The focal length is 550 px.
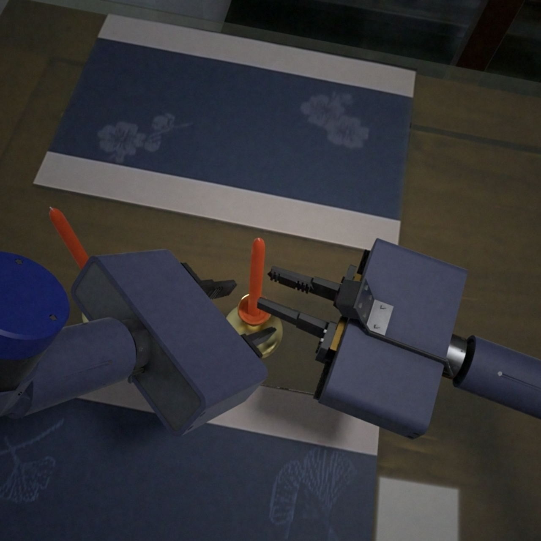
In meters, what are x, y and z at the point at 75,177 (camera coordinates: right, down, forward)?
(-0.242, -0.115, 0.688)

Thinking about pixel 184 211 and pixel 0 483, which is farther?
pixel 184 211

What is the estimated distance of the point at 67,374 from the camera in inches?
13.21

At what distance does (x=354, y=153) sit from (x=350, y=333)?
0.35 meters

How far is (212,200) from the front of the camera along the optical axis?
685mm

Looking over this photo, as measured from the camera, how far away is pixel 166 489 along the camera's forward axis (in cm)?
54.6

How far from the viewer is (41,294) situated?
26.7 cm

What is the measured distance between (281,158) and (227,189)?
0.08 metres

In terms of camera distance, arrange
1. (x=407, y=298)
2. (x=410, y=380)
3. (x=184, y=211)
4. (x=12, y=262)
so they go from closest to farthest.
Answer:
1. (x=12, y=262)
2. (x=410, y=380)
3. (x=407, y=298)
4. (x=184, y=211)

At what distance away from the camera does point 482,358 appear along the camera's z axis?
44.5 centimetres

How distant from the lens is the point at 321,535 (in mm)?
536

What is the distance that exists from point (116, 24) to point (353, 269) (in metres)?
0.56

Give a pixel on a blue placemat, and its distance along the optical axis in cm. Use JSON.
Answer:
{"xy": [320, 154], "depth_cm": 72.2}

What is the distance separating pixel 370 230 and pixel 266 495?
327 mm

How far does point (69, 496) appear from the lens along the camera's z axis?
538mm

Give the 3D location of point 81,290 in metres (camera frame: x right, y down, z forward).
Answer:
(-0.149, 0.016, 0.438)

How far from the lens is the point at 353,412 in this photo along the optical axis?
446 mm

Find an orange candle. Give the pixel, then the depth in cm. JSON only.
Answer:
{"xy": [255, 273], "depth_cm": 46.4}

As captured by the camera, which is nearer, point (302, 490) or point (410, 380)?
point (410, 380)
